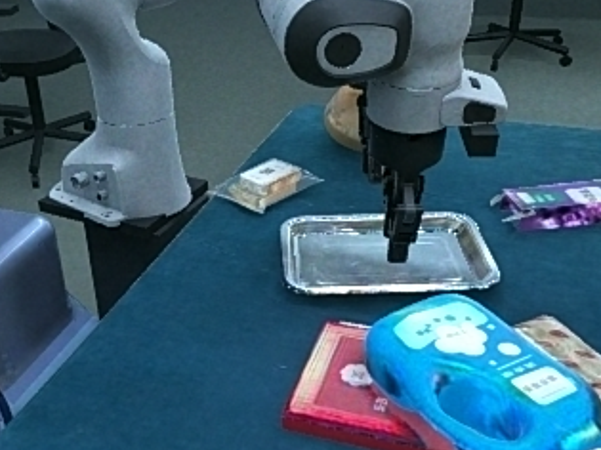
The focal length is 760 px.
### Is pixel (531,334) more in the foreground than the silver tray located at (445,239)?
Yes

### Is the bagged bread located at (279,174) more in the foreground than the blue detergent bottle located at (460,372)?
No

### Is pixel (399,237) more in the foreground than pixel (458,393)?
No

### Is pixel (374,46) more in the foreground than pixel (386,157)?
Yes

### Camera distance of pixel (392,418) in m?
0.731 metres

